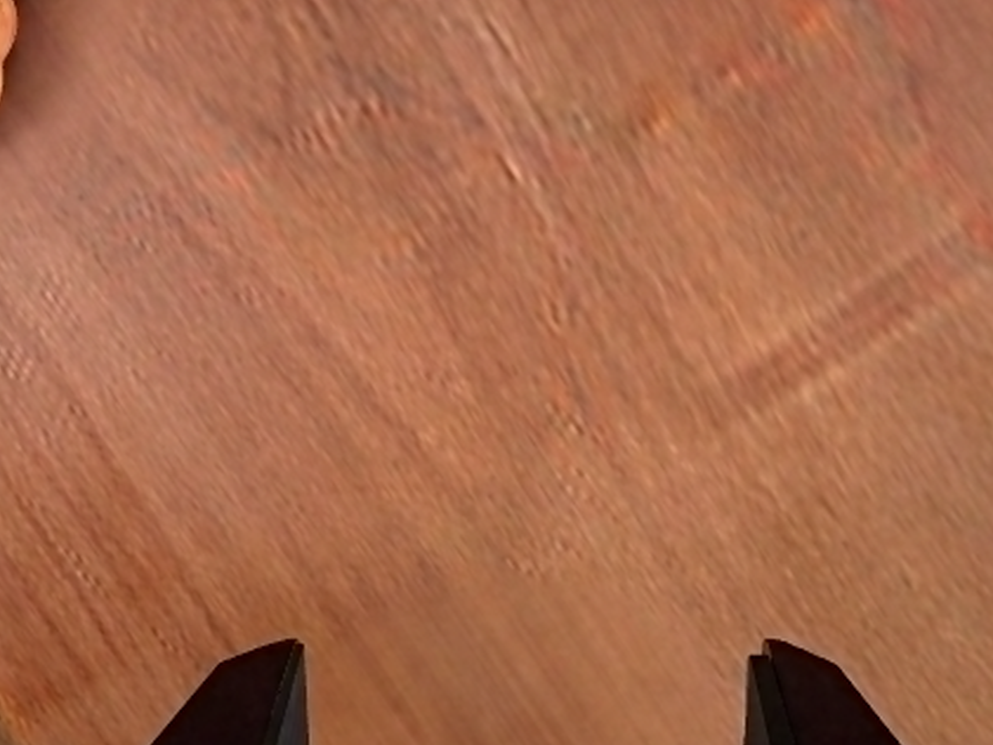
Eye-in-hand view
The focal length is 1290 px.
In its own frame, the gripper should go toward the surface at [267, 60] by 5cm to the left and 7cm up.
To bring the tool in line with the surface at [357, 333], nudge it left.
In the camera picture, the jaws need to travel toward the surface at [357, 333] by going up.
Counting only the direction the gripper points, the surface at [357, 333] is ahead of the jaw tips by 8cm.
